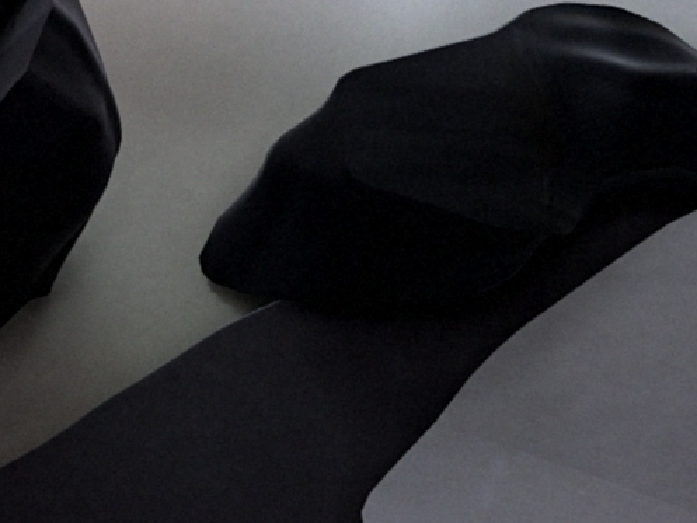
Q1. Work out how far the crumpled black cloth at x=436, y=136 is from the camera's viewpoint.
A1. approximately 39.5 in

Q2. How far away does the point at x=664, y=237 sit from the point where this was shot?
A2. approximately 39.7 in

Q3. Length of the straight line joining the point at x=664, y=237 and the crumpled black cloth at x=436, y=136?
A3. approximately 3.2 in

Q4. What's the 3D distance the point at x=30, y=51 to the point at x=143, y=492?
A4. approximately 5.8 in

Q5. Tell me the distance between the camera and the point at x=30, y=51.
A5. approximately 38.3 in

